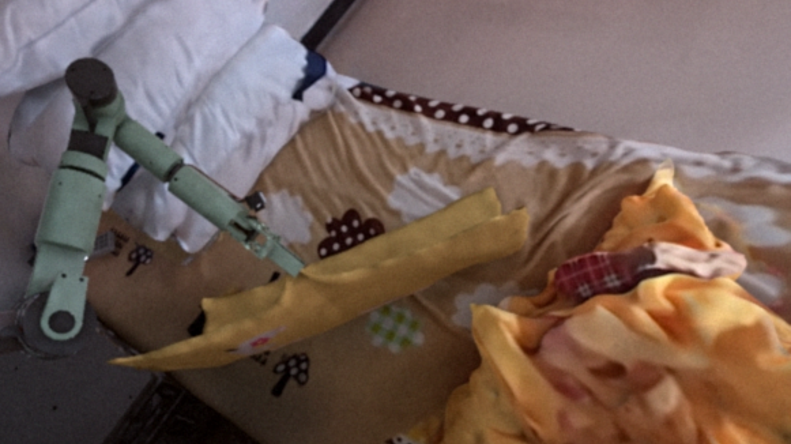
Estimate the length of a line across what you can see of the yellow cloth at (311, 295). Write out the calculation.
True size ≈ 65.4 cm
Endpoints: (133, 366), (526, 211)
Size in pixels = sqrt((526 - 133)^2 + (366 - 211)^2) = 422 px
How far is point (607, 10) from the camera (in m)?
1.607
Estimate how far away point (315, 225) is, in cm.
122.0
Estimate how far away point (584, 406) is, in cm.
75.4
